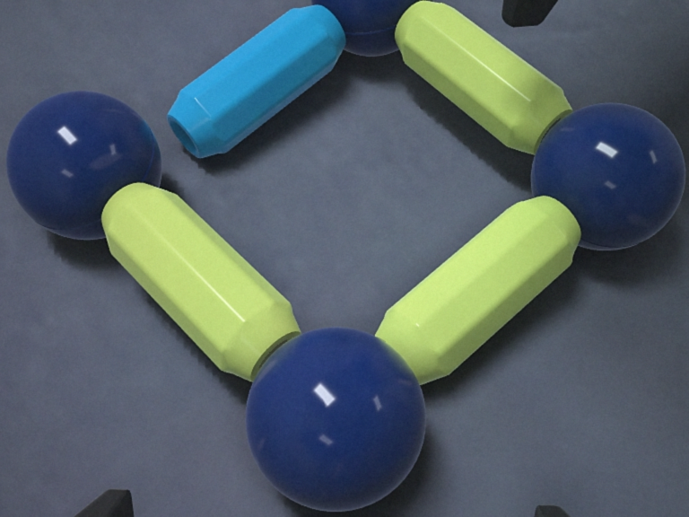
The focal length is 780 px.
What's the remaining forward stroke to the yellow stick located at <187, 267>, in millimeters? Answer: 60 mm
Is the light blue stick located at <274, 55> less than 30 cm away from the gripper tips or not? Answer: Yes
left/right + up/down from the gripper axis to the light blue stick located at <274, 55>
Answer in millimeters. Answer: Left by 19 mm, up by 38 mm
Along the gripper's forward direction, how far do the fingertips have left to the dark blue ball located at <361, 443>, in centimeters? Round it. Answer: 3 cm
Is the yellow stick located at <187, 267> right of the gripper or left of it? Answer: Left
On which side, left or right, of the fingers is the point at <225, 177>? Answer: Left
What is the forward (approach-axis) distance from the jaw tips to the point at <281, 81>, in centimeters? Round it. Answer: 12 cm
